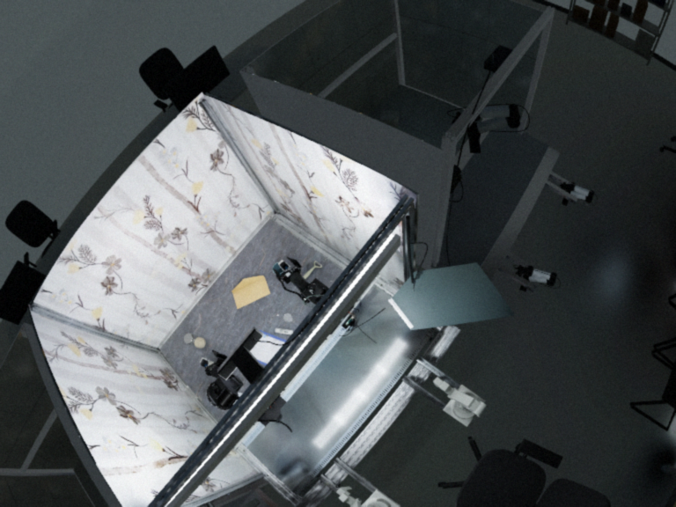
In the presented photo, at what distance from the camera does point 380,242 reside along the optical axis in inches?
35.42

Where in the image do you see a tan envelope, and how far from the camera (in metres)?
[256, 287], 1.963 metres

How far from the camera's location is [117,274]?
1471 mm

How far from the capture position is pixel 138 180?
133.1cm

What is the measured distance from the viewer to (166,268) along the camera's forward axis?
1741 mm

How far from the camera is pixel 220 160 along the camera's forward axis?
5.411ft

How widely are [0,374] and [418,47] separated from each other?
3.148m

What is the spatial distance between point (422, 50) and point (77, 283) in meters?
2.502

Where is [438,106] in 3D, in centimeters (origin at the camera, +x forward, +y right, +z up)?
(228.3, 73.0, 106.9)

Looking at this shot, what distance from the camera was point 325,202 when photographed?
1.493m

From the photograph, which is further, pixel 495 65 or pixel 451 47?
pixel 451 47

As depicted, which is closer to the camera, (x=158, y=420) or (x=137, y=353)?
(x=158, y=420)

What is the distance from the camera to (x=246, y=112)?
1.252 metres

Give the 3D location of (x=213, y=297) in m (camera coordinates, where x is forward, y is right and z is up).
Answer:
(1.994, -0.754, -0.269)

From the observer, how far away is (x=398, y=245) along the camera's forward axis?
3.114 ft

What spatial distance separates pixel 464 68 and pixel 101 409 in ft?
8.889

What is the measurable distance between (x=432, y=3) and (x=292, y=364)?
2111 millimetres

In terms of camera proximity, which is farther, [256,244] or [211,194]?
[256,244]
